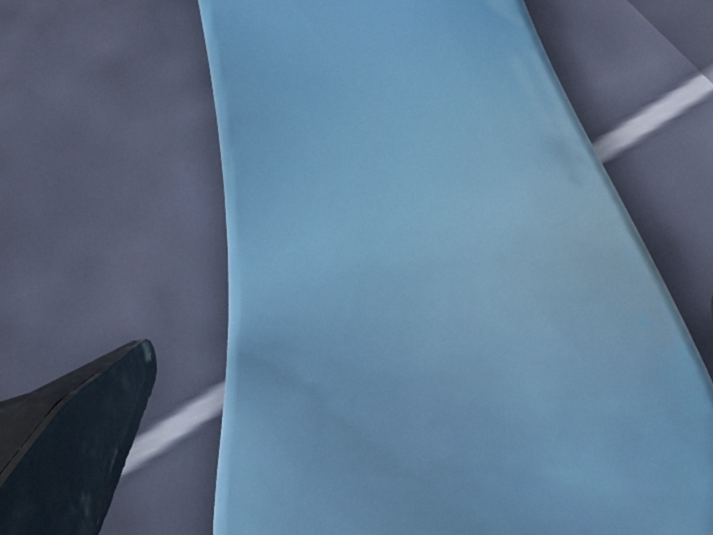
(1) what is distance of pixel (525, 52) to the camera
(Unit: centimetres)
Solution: 15.4cm.
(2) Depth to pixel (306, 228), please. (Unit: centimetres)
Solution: 14.3cm.
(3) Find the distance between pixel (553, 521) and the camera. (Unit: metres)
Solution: 0.122m.
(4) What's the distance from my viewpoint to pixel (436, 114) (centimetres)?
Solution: 15.0cm.
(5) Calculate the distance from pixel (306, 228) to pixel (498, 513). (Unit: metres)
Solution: 0.064m.
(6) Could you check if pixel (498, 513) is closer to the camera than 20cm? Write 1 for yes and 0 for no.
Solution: 1
